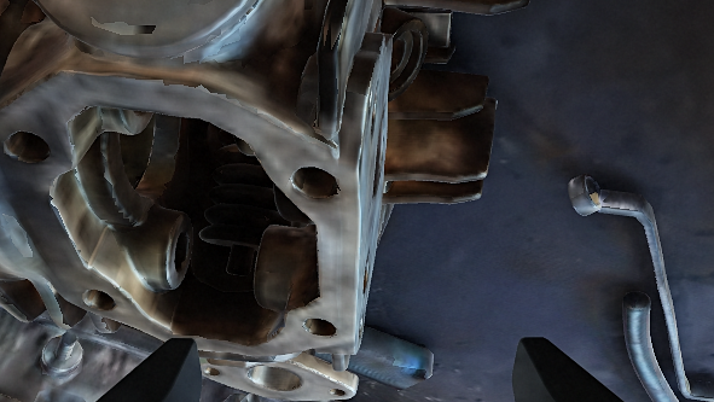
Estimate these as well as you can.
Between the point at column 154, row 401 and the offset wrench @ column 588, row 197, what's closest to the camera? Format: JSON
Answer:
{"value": "point at column 154, row 401"}
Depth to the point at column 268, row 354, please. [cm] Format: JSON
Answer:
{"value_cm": 16.0}
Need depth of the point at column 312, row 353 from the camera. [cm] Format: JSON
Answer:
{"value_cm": 26.0}
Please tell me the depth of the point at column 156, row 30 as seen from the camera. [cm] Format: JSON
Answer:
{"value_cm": 9.8}
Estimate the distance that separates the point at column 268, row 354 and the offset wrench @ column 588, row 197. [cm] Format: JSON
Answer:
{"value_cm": 12.1}
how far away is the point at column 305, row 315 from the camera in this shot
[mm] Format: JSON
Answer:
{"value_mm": 145}
